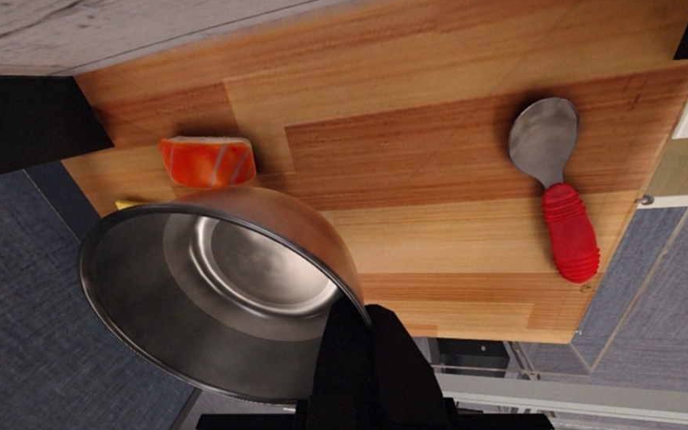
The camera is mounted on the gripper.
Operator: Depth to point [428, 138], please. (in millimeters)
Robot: 142 mm
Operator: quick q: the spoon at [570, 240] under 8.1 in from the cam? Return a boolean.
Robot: True
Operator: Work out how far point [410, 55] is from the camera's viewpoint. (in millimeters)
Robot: 125 mm
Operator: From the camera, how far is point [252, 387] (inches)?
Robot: 4.9 in
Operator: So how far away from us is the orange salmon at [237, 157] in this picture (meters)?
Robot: 0.145 m
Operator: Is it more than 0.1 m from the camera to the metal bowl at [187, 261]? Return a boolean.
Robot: True
